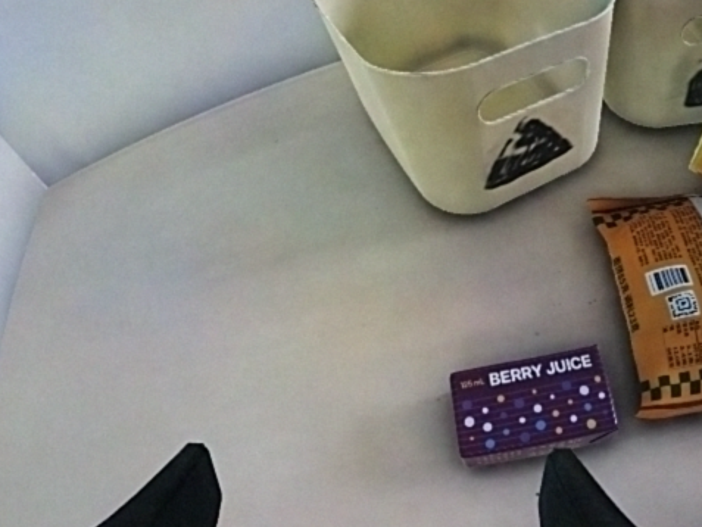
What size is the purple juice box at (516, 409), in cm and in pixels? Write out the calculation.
Physical size ≈ 8.7 cm
Edge pixels: (454, 421), (610, 391)
Size in pixels = √((610 − 454)² + (421 − 391)²) = 159 px
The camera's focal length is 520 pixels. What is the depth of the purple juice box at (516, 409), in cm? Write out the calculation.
Depth = focal length × physical size / size in pixels = 520 × 8.7 / 159 = 28.5 cm
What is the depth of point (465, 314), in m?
0.34
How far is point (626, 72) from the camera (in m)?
0.35
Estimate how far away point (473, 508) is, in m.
0.28
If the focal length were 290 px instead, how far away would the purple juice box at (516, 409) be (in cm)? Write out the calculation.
Depth = focal length × physical size / size in pixels = 290 × 8.7 / 159 = 15.9 cm
